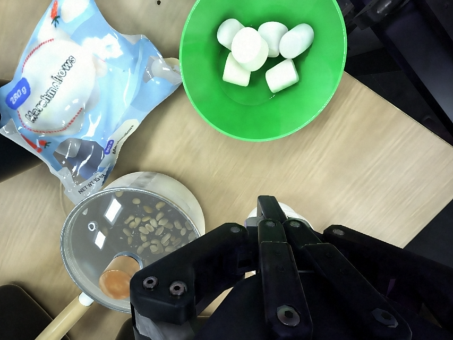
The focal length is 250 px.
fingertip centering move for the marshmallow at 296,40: 4.3 centimetres right, then 12.5 centimetres up
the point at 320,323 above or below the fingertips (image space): below
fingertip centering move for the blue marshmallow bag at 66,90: 18.3 centimetres left, then 7.7 centimetres up
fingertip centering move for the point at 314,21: 6.1 centimetres right, then 14.3 centimetres up
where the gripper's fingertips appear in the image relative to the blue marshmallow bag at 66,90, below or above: below
